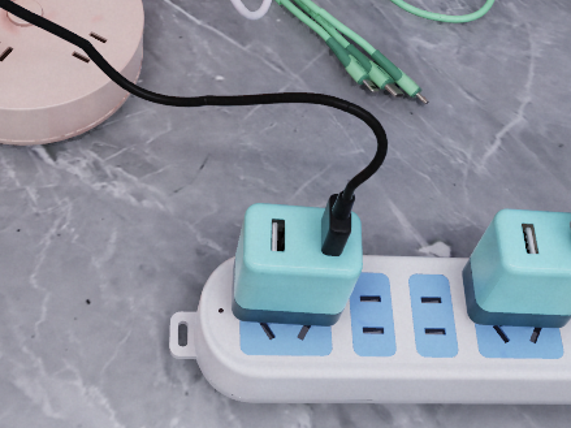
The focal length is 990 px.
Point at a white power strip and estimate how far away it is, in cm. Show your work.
Pixel: (392, 319)
Opposite edges: (430, 403), (431, 257)
Span in pixels = sqrt((431 - 430)^2 + (403 - 257)^2) = 146 px
Physical span: about 5.5 cm
Depth = focal length * physical span / span in pixels = 990 * 5.5 / 146 = 37.3 cm
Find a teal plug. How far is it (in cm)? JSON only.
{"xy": [501, 290], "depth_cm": 35.1}
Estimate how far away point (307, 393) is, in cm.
36.6
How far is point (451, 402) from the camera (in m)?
0.384
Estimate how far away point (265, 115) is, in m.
0.451
